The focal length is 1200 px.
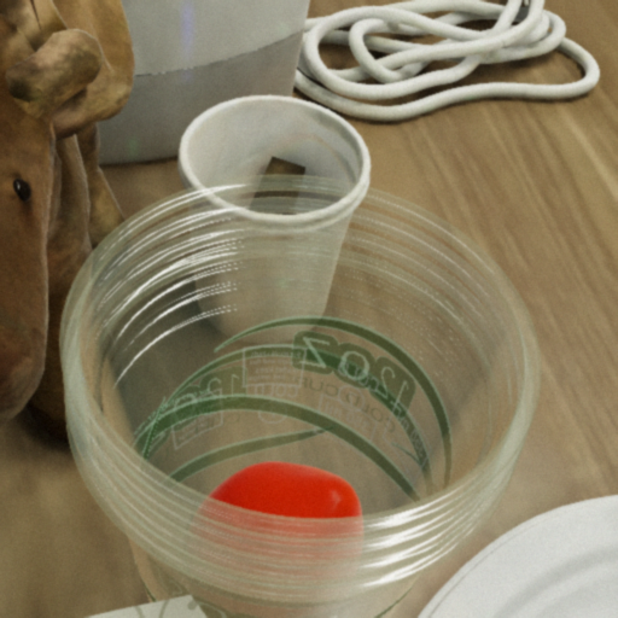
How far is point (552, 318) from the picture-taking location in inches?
17.19

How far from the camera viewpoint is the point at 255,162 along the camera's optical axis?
0.417 metres

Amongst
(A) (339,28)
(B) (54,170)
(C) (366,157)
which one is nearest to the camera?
(B) (54,170)

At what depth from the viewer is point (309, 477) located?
29.0 cm

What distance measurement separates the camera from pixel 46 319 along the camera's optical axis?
0.781ft

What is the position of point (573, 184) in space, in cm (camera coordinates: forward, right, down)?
(49.1, 10.9, -5.1)

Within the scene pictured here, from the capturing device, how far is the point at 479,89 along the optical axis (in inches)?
20.49

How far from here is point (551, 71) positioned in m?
0.546

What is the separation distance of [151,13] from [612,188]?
0.659 feet

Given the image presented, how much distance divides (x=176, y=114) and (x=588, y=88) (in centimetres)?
19.0

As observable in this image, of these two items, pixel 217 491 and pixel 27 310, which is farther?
pixel 217 491

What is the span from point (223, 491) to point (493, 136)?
0.262 m

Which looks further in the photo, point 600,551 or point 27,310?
point 600,551

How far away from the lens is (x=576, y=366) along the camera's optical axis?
42.1 cm

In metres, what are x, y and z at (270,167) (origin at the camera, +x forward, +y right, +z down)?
(0.410, -0.013, -0.049)

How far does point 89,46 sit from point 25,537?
16.4 cm

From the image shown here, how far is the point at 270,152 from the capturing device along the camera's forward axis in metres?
0.416
